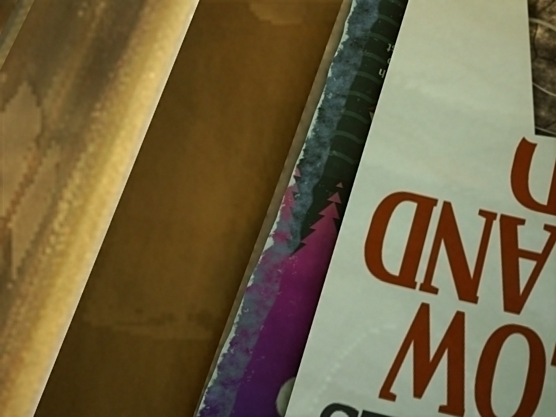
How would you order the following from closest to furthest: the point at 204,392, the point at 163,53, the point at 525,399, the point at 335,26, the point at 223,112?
1. the point at 163,53
2. the point at 525,399
3. the point at 204,392
4. the point at 335,26
5. the point at 223,112

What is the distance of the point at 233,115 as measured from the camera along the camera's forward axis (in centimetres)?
40.2

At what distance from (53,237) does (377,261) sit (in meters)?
0.141

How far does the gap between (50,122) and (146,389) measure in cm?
17.2

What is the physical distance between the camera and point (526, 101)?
342 millimetres

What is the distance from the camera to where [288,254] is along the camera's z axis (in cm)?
33.8

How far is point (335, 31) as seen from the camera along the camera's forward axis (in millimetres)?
376

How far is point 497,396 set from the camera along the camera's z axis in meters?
0.298

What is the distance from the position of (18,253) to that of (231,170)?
21.5 centimetres

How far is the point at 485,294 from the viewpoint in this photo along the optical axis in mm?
311

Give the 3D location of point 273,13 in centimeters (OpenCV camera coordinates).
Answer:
(-0.1, -4.8, 42.4)

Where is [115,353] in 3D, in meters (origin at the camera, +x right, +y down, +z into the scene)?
(-0.034, 0.030, 0.358)

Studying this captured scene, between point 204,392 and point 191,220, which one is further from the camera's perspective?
point 191,220

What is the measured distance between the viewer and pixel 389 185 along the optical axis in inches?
12.81

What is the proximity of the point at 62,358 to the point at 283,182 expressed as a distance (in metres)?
0.059

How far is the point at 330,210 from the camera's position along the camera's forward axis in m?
0.345

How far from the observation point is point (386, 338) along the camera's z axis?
0.998ft

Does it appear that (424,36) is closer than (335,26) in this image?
Yes

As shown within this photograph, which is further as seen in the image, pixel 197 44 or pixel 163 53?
pixel 197 44

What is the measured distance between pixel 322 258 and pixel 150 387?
0.047 metres

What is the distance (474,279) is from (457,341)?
1.4 centimetres

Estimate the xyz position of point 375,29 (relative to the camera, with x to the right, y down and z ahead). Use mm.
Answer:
(21, -39, 372)

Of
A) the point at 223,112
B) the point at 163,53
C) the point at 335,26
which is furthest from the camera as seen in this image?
the point at 223,112
